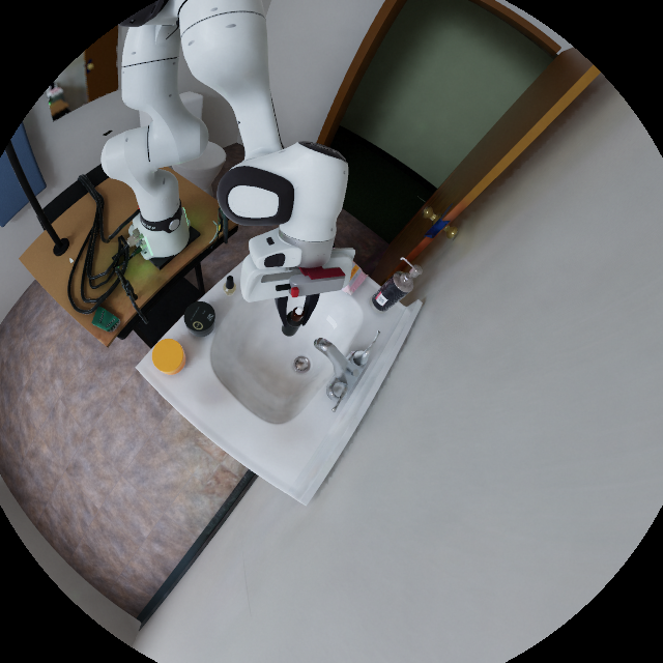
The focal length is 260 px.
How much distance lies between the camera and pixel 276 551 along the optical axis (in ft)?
1.263

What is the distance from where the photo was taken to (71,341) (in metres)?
0.988

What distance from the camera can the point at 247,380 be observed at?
0.630m

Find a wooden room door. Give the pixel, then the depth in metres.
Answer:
(430,215), 0.906 metres

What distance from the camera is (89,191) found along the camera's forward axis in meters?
0.556

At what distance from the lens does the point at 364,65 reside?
1063mm

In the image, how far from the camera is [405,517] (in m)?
0.234

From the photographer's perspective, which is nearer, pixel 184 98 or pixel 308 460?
pixel 308 460

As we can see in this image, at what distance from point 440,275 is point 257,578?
3.141ft

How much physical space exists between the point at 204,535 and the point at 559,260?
1.669m

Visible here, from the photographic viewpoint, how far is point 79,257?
1.651ft

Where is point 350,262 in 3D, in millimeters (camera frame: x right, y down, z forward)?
(34, -123, 447)

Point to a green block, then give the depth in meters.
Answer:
[112, 321], 0.505 meters

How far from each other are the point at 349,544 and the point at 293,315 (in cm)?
39.9

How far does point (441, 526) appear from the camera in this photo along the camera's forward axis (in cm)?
18.4

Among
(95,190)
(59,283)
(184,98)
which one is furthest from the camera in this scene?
(184,98)

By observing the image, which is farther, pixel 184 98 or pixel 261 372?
pixel 184 98

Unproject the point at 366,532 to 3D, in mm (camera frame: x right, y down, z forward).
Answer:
(45, 261, 261)

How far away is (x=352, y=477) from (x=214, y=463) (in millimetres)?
1040
